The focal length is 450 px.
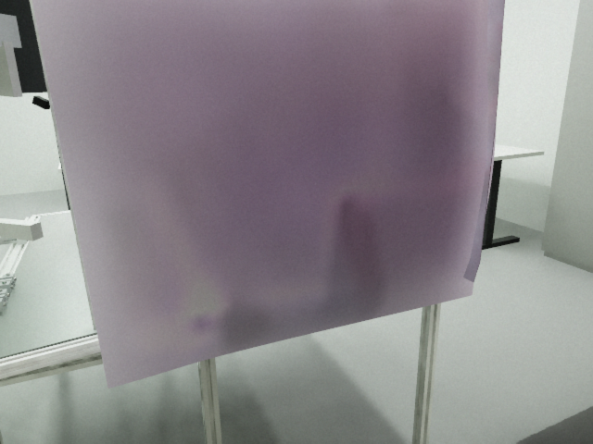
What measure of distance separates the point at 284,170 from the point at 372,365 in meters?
1.387

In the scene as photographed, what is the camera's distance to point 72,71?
31.28 inches

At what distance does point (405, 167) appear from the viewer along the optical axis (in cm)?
114.1

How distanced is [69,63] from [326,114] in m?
0.533

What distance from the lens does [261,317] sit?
3.691ft

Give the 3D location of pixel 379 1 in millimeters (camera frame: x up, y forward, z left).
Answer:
(497, 1019, -186)

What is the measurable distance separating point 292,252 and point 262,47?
0.474 m

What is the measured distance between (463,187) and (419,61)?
36.0 cm

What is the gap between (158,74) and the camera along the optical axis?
862 mm

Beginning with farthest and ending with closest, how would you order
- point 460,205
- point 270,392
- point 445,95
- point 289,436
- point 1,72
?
point 270,392
point 289,436
point 460,205
point 445,95
point 1,72

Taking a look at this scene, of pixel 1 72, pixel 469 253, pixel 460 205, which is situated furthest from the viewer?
pixel 469 253

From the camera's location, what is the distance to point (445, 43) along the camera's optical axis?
111.9 centimetres

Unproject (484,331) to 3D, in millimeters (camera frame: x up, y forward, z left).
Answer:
(-572, 2384, -977)

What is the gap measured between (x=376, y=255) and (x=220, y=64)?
62.4cm

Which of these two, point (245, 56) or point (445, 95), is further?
point (445, 95)

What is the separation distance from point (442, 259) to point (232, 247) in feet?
2.060

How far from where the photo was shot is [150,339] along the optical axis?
1.006 meters

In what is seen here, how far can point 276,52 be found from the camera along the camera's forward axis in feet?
3.115

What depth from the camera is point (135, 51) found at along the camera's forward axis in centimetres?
83.2

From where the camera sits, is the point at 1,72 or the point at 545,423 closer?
the point at 1,72

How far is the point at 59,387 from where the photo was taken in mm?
1969

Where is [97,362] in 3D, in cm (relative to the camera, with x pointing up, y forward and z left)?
(-32.3, 102.0, 45.7)

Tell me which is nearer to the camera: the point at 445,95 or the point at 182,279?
the point at 182,279
